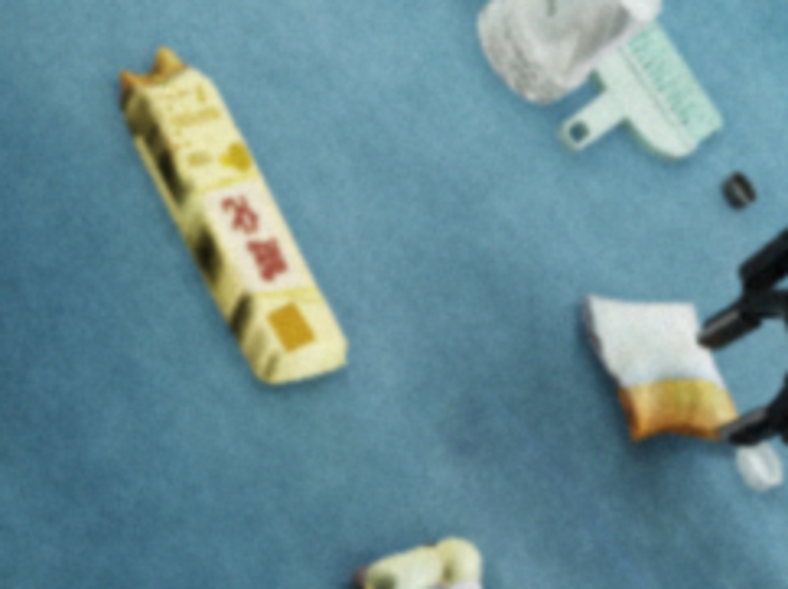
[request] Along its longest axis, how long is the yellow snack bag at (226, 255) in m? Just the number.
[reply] 0.184
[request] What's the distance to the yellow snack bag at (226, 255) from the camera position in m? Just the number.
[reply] 1.041
